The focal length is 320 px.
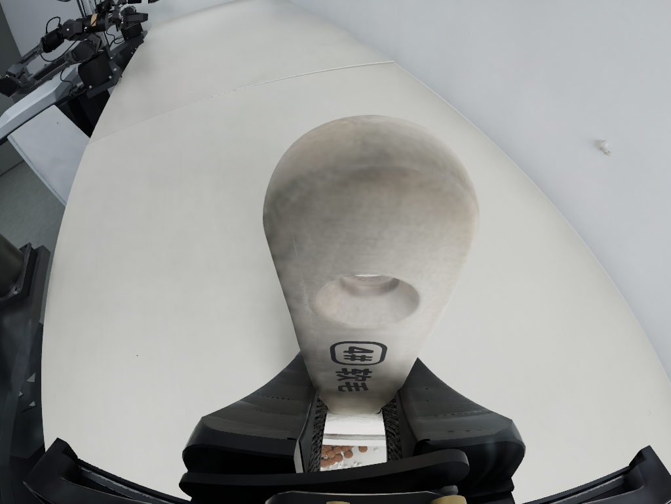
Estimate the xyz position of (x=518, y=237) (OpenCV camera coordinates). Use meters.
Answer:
(0.222, -0.017, 0.343)

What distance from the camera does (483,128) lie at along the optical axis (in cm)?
46.4

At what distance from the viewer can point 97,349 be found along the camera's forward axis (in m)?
0.270

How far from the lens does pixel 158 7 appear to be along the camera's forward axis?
1193 mm

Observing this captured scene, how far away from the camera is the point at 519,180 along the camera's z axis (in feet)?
1.319

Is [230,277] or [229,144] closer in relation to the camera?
[230,277]

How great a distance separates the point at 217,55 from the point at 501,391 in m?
0.950

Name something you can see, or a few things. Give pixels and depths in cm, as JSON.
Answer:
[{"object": "paint brush", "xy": [396, 181], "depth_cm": 2.7}]

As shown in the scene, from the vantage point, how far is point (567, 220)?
35.7 cm

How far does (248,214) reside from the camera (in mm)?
371

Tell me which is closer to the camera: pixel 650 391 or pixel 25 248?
pixel 650 391

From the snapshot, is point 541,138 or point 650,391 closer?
point 650,391

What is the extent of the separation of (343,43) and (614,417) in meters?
0.914

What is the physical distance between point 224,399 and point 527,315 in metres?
0.306

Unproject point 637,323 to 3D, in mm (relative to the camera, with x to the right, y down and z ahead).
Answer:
(378, 89, 265)

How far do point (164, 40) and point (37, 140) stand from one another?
2.064 ft

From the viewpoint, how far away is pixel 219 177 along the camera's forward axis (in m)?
0.413

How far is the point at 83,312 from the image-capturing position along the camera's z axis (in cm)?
29.5
